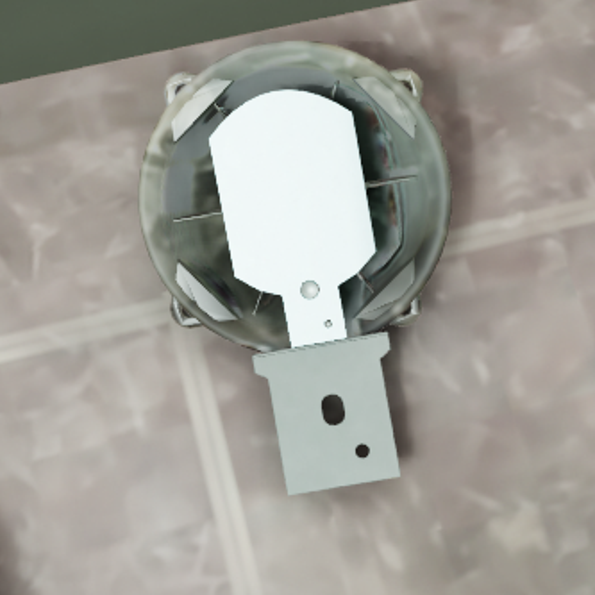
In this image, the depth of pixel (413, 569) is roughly 35.7 cm.
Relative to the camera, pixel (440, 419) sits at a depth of 37.0 cm.
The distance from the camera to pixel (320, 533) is 36.0 cm.
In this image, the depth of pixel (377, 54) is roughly 40.4 cm.
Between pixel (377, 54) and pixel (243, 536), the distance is 14.4 cm.
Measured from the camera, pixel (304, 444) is 35.1 cm away.
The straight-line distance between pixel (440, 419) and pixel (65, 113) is 13.6 cm.
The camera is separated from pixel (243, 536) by 35.9 cm.
